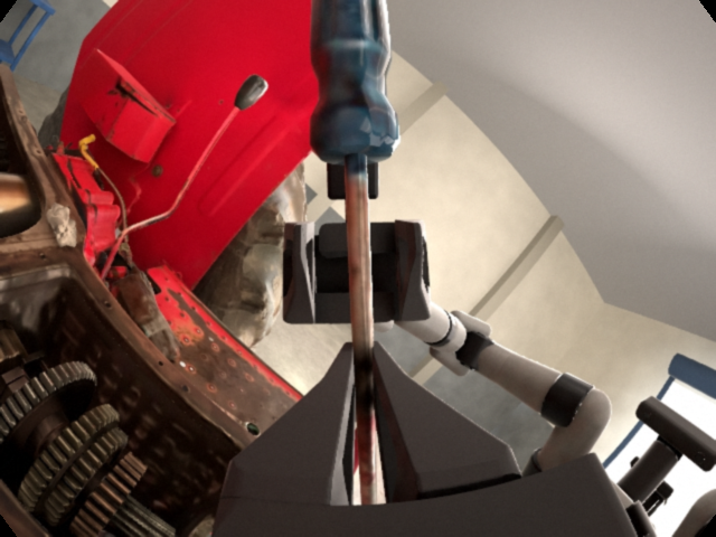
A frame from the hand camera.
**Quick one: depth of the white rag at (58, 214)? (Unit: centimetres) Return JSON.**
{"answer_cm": 24}

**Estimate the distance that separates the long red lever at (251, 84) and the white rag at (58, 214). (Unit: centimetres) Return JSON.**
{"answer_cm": 34}

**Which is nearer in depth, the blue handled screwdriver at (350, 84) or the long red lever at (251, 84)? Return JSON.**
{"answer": "blue handled screwdriver"}

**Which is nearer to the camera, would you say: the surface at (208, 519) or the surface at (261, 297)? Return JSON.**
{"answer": "surface at (208, 519)"}

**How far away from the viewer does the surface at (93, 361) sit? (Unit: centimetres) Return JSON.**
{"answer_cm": 27}

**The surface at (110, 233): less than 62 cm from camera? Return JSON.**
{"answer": true}

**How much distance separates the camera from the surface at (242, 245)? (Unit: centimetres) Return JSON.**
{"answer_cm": 67}

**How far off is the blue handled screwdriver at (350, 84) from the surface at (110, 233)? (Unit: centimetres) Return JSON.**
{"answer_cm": 53}

